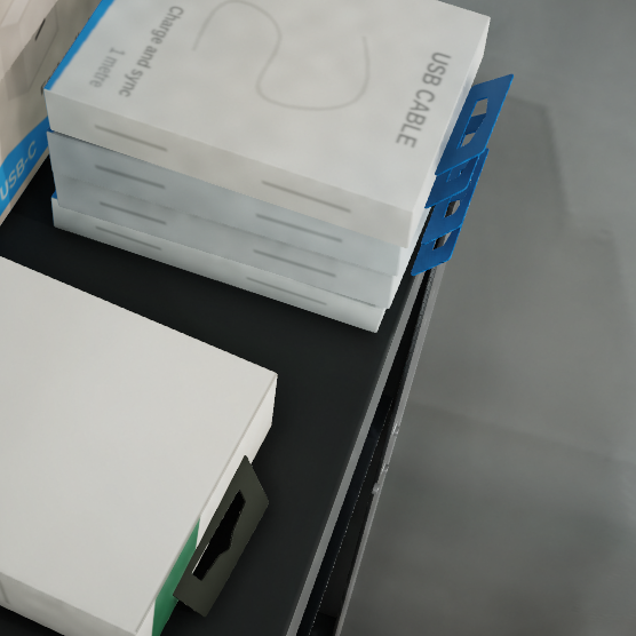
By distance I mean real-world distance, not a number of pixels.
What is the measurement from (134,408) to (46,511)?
4.5 centimetres

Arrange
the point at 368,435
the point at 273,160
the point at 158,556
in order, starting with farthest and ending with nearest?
the point at 368,435
the point at 273,160
the point at 158,556

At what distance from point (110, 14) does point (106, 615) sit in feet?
0.718

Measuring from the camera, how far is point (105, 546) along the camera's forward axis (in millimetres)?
377

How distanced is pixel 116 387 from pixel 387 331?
0.121 metres

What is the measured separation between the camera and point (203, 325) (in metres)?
0.476

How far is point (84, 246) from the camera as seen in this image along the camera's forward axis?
0.493 m

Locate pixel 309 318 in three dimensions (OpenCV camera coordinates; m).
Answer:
(-0.003, 0.000, 0.482)

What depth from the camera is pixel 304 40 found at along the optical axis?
455mm

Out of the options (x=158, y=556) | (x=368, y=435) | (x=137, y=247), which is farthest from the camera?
(x=368, y=435)

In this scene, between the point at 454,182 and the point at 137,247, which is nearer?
the point at 454,182

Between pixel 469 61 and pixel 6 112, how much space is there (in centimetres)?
17.3

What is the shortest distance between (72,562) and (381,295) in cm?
15.3

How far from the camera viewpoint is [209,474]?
0.394 m

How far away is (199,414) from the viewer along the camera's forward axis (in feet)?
1.331

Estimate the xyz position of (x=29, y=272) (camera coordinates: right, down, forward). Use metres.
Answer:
(-0.100, -0.016, 0.430)

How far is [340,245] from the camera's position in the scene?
0.442 m

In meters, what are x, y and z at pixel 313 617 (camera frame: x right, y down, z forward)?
(-0.002, 0.148, 0.608)

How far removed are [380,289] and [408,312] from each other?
0.214ft

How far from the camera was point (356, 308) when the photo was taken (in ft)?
1.543

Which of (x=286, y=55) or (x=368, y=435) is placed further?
(x=368, y=435)

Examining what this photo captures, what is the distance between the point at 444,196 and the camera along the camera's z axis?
1.474 ft
